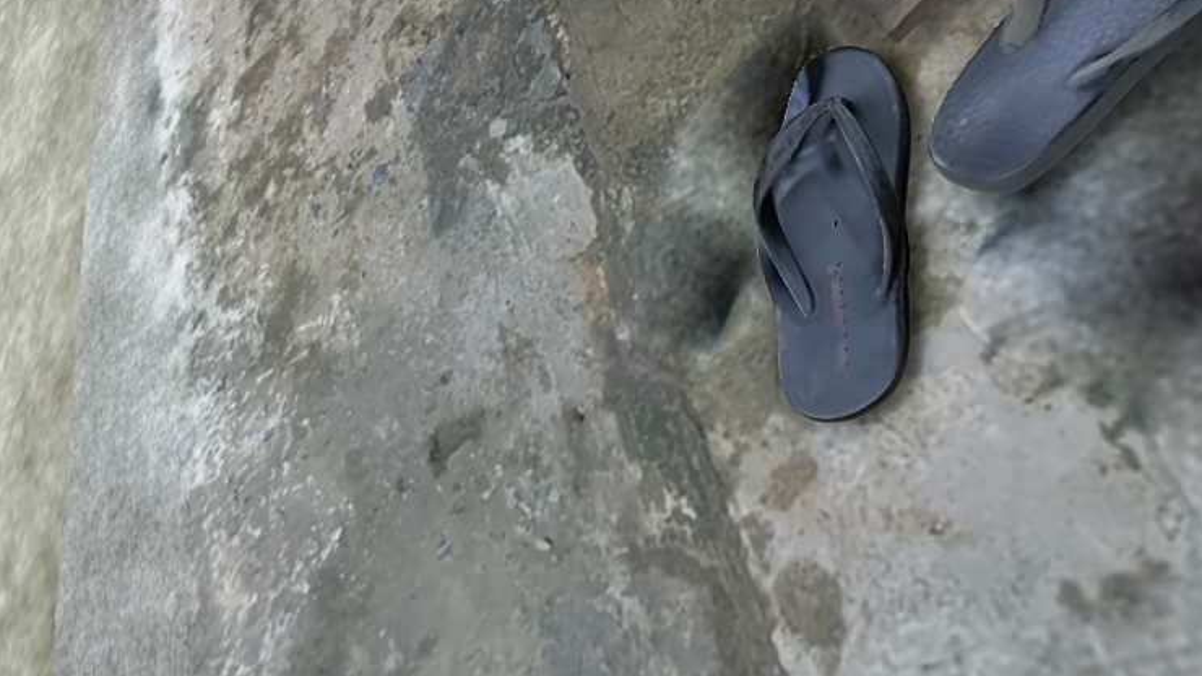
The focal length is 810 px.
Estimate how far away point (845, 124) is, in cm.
53.7
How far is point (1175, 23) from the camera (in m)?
0.449
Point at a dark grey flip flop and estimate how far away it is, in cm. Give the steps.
Pixel: (827, 244)
Endpoints: (830, 422), (833, 47)
Span in the image = √((833 - 830)² + (422 - 47)²) = 375 px
Real span ≈ 27.7 cm
Distance = focal length × real span / span in the image = 810 × 27.7 / 375 = 59.8 cm
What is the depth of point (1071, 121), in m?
0.485
